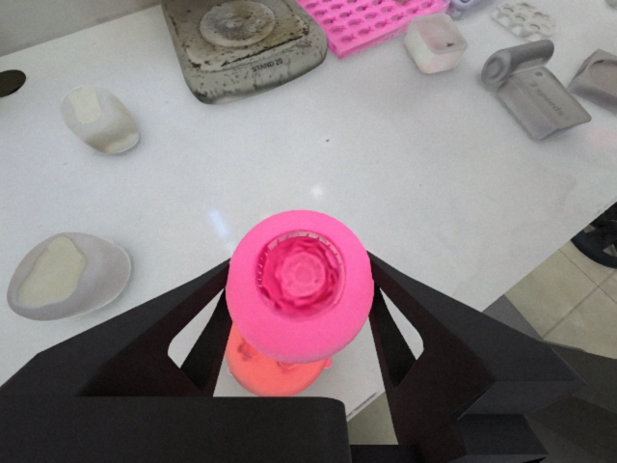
Q1. open gripper how much for the pink round mold at column 284, row 258? Don't use digits.
A1. seventy-four millimetres

Q2. What depth does the camera see the translucent square mold at column 425, row 34 at? Don't use digits.
A2. two hundred forty-two millimetres

Q3. Need to know how long the translucent square mold at column 425, row 34 is before moving on. Don't use digits.
A3. eighty-four millimetres

Q4. Which is closer to where the photo was taken from, the white flower cluster mold at column 531, row 30 or the pink round mold at column 284, row 258?
A4. the pink round mold

Q5. how far away is the white flower cluster mold at column 531, row 30 from the pink round mold at column 284, row 258
Don't use digits.
A5. four hundred eighty-one millimetres

